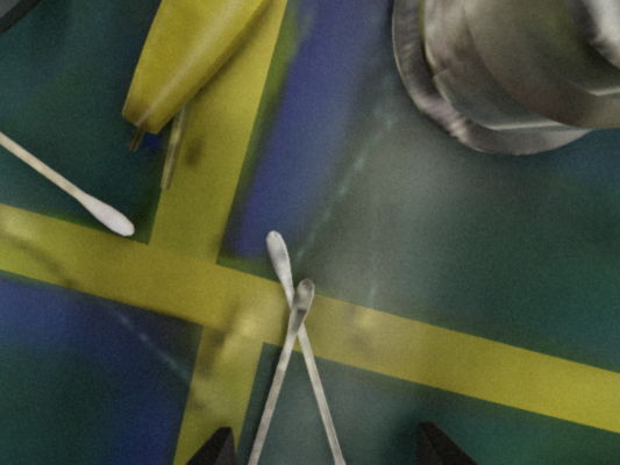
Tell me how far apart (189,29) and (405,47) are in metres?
0.04

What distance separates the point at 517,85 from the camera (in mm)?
60

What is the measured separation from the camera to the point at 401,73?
0.283ft

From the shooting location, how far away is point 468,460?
79 millimetres

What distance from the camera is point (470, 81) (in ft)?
0.23

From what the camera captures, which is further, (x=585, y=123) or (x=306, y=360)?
(x=306, y=360)

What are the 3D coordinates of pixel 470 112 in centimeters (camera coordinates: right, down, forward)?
(3.0, -2.2, 8.1)

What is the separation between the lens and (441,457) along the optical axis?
8.1 centimetres

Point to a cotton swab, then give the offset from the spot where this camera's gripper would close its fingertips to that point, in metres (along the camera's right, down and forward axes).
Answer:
(325, 417), offset (0.000, -0.006, 0.000)

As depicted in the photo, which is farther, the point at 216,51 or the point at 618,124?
the point at 216,51

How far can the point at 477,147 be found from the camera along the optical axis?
0.09m

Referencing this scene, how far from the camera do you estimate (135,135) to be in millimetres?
89

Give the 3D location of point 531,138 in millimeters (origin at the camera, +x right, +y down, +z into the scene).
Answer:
(44, -19, 87)

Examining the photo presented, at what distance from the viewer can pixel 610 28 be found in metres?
0.04

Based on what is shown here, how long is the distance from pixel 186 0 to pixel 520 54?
0.06 metres

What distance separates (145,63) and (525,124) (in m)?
0.07

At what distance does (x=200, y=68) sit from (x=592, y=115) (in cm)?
6.5

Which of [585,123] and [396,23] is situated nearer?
[585,123]
